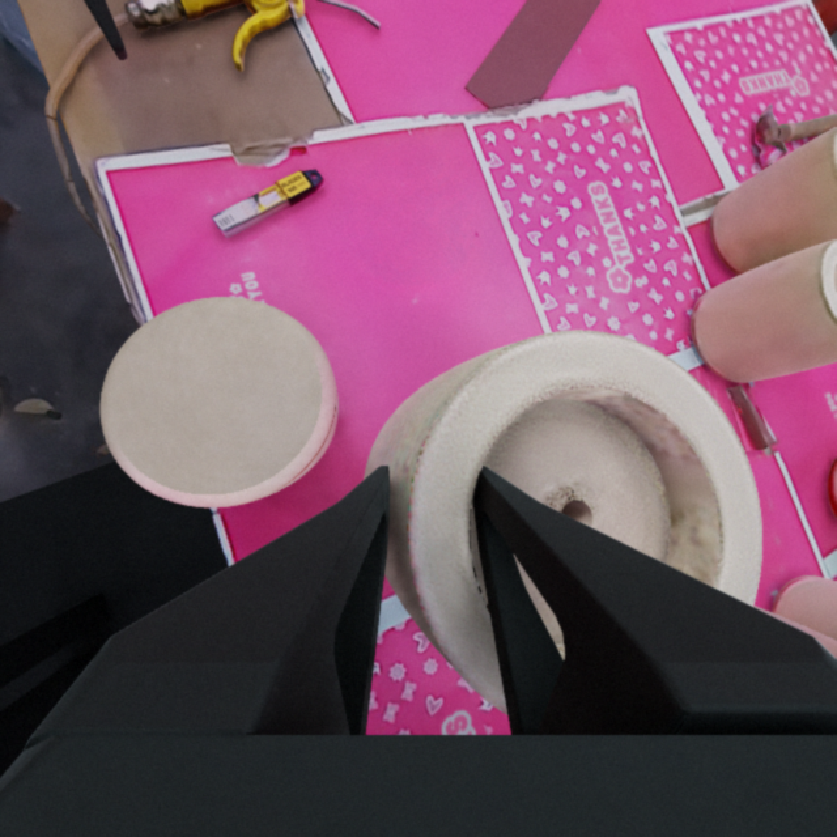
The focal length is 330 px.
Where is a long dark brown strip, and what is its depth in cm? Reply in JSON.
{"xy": [518, 76], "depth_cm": 44.4}
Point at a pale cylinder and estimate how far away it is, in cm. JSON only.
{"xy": [202, 395], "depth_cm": 20.5}
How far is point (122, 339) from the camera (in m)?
0.91
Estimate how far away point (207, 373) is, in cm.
20.8
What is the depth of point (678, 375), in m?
0.11
